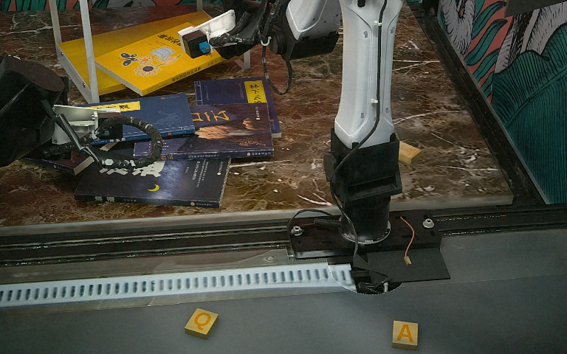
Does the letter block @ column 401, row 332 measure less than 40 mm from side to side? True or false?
true
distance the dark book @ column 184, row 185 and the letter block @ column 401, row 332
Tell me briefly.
Close to 399 mm.
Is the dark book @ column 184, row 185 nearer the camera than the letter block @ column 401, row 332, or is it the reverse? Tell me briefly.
Going with the letter block.
